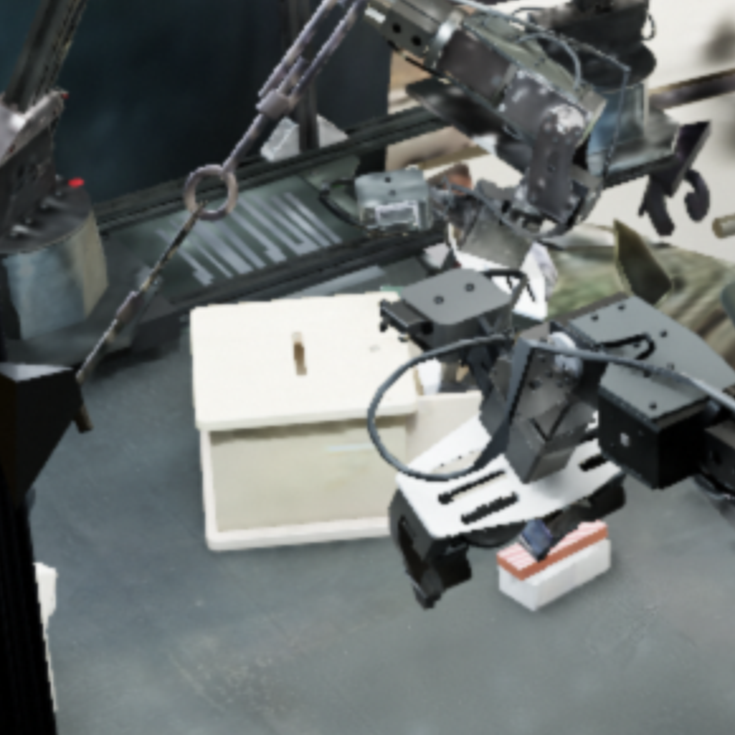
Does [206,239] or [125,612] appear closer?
[125,612]

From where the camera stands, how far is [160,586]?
193.6 cm

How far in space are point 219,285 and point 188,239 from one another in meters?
0.116

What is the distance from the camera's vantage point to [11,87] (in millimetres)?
2067

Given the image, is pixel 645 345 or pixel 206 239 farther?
pixel 206 239

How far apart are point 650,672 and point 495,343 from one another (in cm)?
43.1

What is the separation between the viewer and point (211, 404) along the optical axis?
1923 mm

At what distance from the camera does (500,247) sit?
1.933m

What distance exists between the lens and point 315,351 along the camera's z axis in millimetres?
1974

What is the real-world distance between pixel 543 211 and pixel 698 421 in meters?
0.616

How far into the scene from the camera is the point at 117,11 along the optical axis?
231.8 centimetres

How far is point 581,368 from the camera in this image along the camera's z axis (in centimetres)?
137.0

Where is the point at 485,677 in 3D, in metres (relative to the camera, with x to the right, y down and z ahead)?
(0.076, 0.199, 1.832)

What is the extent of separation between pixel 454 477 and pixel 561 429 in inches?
2.32

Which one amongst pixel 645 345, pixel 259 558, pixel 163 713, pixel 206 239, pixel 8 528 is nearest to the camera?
pixel 8 528

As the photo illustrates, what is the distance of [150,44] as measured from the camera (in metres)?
2.356

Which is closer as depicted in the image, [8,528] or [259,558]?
[8,528]

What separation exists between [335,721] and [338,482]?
20.8 cm

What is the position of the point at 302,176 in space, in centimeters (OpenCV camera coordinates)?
(-5.5, -16.3, 242.4)

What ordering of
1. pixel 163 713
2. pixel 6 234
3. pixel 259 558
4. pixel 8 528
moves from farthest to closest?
pixel 6 234 > pixel 259 558 > pixel 163 713 > pixel 8 528

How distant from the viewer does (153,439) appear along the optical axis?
2.090 metres

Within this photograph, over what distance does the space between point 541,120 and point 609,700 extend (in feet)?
1.271

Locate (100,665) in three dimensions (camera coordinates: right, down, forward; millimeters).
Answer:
(-173, 193, 1866)
